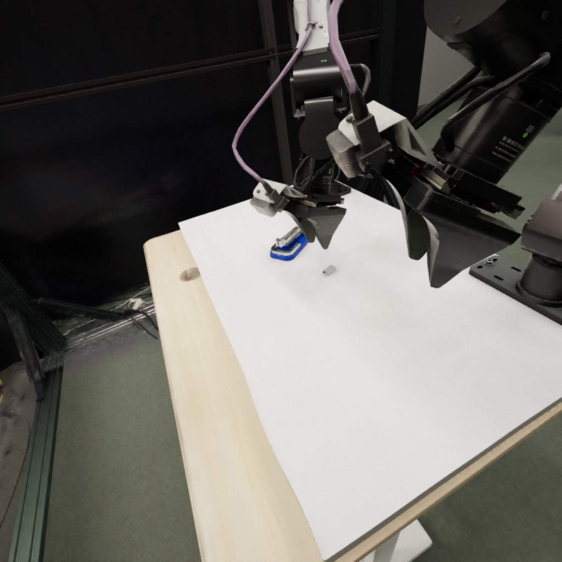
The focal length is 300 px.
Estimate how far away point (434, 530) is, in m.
0.75
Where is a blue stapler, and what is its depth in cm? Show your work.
Pixel: (286, 243)
Opposite edges: (282, 237), (295, 257)
Size in the image = √((295 − 282)² + (257 − 237)²) = 24 px
Actual size ≈ 5.3 cm
Distance = focal length × actual size / size in the image = 300 × 5.3 / 24 = 66.2 cm
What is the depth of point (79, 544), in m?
0.84
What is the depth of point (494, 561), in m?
0.70
